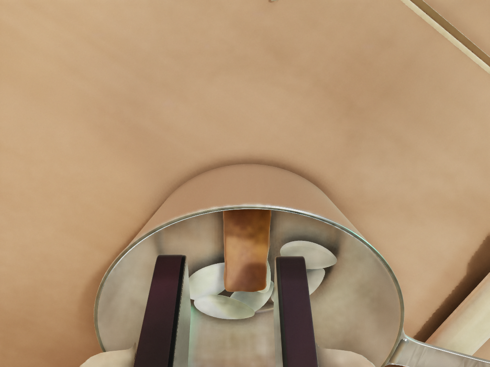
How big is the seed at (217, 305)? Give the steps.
Actual size ≈ 1.8 cm
Opposite edges: (194, 301), (254, 313)
Apparent size = √((254 − 194)² + (313 − 301)²) = 61 px
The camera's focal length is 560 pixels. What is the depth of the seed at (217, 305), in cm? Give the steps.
Depth = focal length × actual size / apparent size = 560 × 1.8 / 61 = 16.5 cm
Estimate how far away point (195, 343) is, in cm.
16.0
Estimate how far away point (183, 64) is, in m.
0.130
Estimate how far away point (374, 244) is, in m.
0.160
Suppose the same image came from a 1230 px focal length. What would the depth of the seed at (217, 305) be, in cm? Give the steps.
Depth = focal length × actual size / apparent size = 1230 × 1.8 / 61 = 36.3 cm
